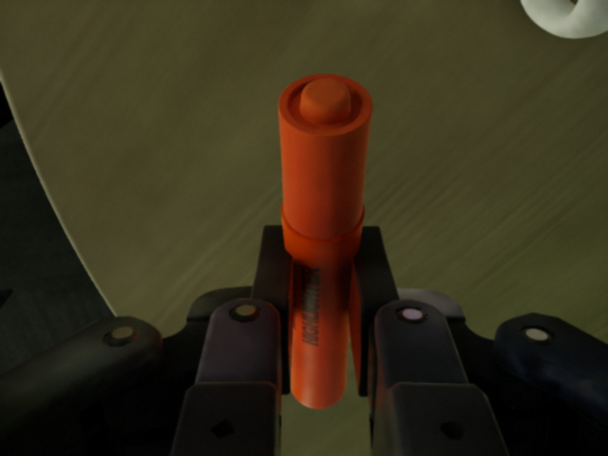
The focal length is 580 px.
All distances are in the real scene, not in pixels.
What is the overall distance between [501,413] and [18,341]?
137.4cm

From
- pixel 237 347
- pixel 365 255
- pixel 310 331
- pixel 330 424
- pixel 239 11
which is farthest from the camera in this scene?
pixel 330 424

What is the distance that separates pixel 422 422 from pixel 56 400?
48 mm

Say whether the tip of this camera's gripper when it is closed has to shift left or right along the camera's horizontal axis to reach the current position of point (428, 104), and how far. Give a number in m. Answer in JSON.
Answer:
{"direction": "right", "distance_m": 0.048}

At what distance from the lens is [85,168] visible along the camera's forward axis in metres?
0.261

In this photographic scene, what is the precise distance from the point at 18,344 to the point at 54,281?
0.205m

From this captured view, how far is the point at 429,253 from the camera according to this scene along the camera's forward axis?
28.2 centimetres

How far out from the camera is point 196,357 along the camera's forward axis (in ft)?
0.311

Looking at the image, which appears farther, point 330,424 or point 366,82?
point 330,424

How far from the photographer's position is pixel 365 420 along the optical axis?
34.0 centimetres

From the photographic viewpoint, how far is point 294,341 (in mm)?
154

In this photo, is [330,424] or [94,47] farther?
[330,424]

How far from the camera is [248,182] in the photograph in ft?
0.867

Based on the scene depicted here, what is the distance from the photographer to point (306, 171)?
0.325 feet

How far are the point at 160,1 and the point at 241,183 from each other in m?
0.083

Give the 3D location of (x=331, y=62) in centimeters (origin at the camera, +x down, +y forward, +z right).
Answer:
(-6.7, 23.7, 1.1)

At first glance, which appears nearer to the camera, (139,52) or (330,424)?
(139,52)

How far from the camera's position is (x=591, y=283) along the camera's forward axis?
290 millimetres

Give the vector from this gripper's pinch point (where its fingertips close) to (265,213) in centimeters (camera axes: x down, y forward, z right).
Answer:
(-1.6, 12.9, -2.2)

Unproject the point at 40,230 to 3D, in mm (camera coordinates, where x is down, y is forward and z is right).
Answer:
(5, 1137, -513)

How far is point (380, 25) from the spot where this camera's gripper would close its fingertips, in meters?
0.127

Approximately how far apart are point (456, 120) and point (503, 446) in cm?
20.0

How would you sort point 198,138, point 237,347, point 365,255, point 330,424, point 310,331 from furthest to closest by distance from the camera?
point 330,424 → point 198,138 → point 310,331 → point 365,255 → point 237,347

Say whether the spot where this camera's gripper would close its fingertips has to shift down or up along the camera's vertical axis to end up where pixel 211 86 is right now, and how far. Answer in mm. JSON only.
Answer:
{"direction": "up", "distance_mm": 68}

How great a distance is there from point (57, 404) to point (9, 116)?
757 mm

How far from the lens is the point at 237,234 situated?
0.911 ft

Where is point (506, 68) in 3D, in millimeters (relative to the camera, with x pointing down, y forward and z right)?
(-65, 237, 82)
